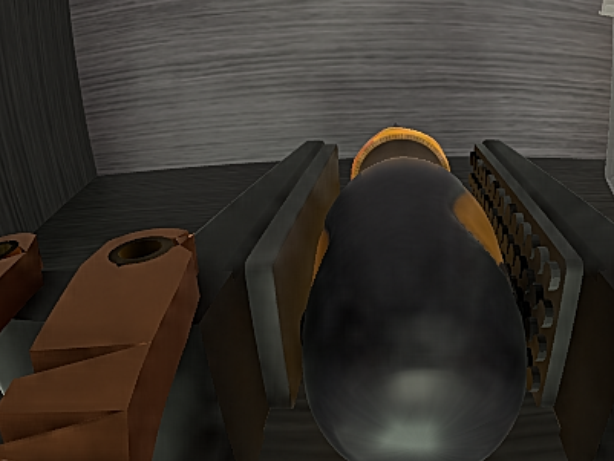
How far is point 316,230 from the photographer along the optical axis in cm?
7.7

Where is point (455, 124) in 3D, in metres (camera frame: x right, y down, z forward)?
(0.079, -0.058, 0.250)

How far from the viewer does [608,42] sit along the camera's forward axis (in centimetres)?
21.7

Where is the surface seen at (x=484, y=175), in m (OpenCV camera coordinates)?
(0.032, -0.010, 0.084)

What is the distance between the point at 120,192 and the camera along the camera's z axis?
9.81 inches

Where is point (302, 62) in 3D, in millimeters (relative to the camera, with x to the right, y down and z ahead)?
(-4, -88, 242)

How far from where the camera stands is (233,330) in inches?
1.80

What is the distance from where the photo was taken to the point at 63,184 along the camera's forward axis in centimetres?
24.2

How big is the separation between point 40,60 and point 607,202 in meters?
0.287

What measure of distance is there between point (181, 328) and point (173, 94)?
0.805 ft

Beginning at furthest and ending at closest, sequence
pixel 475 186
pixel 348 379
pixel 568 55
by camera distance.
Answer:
pixel 568 55 → pixel 475 186 → pixel 348 379

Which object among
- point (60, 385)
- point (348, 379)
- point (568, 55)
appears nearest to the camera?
point (60, 385)

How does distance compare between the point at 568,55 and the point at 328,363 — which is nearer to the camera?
the point at 328,363

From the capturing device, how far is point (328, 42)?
0.237 metres

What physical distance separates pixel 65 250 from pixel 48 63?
104 mm

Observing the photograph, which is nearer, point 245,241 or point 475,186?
point 245,241

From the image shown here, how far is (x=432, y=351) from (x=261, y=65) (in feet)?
0.750

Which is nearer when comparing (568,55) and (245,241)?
(245,241)

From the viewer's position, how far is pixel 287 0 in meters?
0.228

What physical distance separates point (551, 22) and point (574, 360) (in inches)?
9.29

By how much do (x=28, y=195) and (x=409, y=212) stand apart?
21.3 centimetres

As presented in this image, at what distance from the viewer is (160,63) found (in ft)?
0.812

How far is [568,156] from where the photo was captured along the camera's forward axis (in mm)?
251
